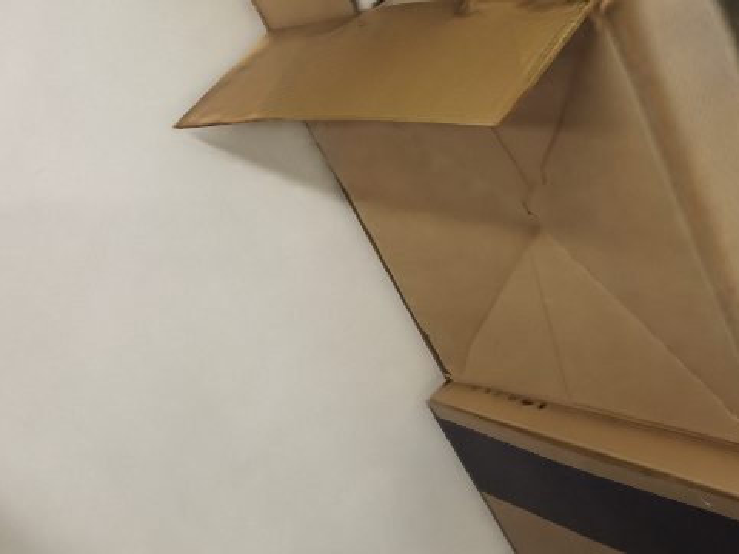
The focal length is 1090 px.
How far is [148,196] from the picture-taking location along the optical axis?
1280mm

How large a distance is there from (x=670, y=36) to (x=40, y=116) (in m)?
0.67

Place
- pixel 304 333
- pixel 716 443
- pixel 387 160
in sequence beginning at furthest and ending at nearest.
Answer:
pixel 304 333 > pixel 387 160 > pixel 716 443

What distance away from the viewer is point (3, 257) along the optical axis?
119.2 cm

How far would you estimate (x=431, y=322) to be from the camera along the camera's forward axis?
58.17 inches

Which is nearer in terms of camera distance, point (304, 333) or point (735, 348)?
point (735, 348)

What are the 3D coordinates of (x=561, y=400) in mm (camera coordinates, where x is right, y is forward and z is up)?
(241, 1370, -156)

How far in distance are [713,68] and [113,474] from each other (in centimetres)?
81.0

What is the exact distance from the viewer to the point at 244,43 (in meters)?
1.33

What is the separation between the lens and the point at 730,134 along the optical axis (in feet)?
3.39

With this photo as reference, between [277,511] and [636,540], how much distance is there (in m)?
0.46

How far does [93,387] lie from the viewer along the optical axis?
4.167ft

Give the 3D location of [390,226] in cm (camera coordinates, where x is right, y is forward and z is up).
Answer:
(2.7, 139.2, 6.4)

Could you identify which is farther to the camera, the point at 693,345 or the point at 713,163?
the point at 693,345

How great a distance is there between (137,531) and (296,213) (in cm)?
44.0

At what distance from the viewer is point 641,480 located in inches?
48.50

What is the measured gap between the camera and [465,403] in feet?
4.87

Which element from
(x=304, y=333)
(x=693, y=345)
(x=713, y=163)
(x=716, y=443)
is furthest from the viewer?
(x=304, y=333)

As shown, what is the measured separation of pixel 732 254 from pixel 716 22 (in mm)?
220

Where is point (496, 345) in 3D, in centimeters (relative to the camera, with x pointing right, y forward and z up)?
(16.5, 141.6, -8.9)

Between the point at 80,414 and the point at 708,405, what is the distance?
70.8 centimetres

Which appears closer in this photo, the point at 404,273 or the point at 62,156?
the point at 62,156

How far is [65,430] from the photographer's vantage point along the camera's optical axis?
4.124 ft
